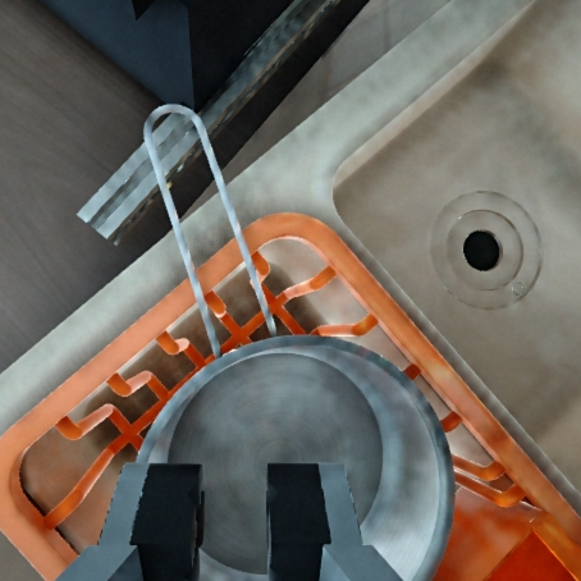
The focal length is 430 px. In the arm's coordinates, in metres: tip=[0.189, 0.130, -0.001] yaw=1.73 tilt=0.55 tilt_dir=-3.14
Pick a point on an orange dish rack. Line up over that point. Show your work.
Orange dish rack: at (550, 545)
Where the gripper would land: (224, 408)
Offset right in the picture: about 0.098 m
Offset up in the picture: about -0.036 m
Picture right, in the arm's axes = (cos(yaw), sin(yaw)) = (cos(1.73), sin(1.73)) = (-0.159, 0.987)
Picture up, in the arm's axes = (-sin(yaw), cos(yaw)) = (-0.987, -0.159)
Move = offset right * picture right + offset up * picture up = 0.098 * (-0.159, 0.987) + (-0.036) * (-0.987, -0.159) = (0.020, 0.102) m
Target = tip + move = (0.189, 0.130) + (0.020, 0.102) = (0.209, 0.232) m
Length of the move = sqrt(0.020^2 + 0.102^2) = 0.104 m
Lined up to begin with (within 0.02 m)? 0.104 >= 0.02, so no
